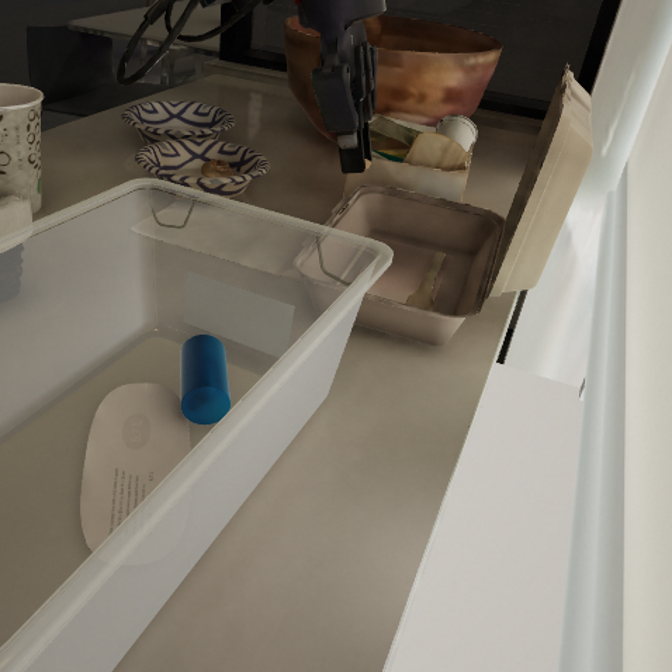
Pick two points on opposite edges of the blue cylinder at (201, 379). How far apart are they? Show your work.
Actual span ≈ 3.1 cm
Opposite edges: (179, 379), (227, 379)
Apparent span = 227 - 179 = 48 px
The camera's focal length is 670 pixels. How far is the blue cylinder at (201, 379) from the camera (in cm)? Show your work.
Distance = focal length · actual span / apparent span = 670 · 3.1 / 48 = 43.3 cm
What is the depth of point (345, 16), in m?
0.535
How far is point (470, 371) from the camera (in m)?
0.513
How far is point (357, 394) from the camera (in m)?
0.478
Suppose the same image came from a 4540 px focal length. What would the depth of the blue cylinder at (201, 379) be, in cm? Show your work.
Distance = focal length · actual span / apparent span = 4540 · 3.1 / 48 = 293.2 cm
